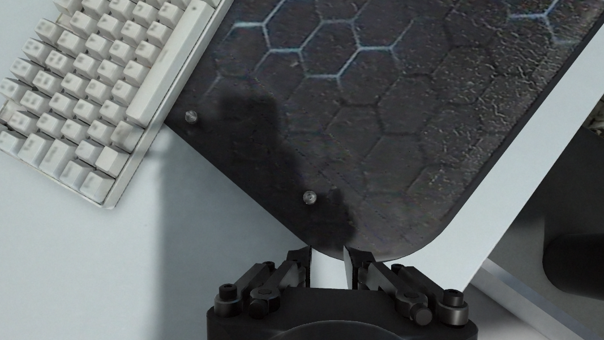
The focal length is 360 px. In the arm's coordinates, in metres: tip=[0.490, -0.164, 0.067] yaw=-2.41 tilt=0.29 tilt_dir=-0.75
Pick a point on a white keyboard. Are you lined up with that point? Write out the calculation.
White keyboard: pixel (66, 92)
Spot straight below the gripper: (327, 249)
Error right in the picture ≈ -0.219 m
Error up in the picture ≈ 0.126 m
Picture right, in the arm's axes = (cos(yaw), sin(yaw)) = (cos(-2.41), sin(-2.41)) = (-0.744, -0.668)
Picture up, in the arm's axes = (-sin(yaw), cos(yaw)) = (0.668, -0.744)
Move = error right * picture right + error up * picture up = -0.219 * (-0.744, -0.668) + 0.126 * (0.668, -0.744) = (0.247, 0.053) m
New position = tip + move = (0.490, -0.164) + (0.247, 0.053) = (0.737, -0.111) m
Length of the move = sqrt(0.247^2 + 0.053^2) = 0.253 m
Lined up (within 0.02 m)? 0.253 >= 0.02, so no
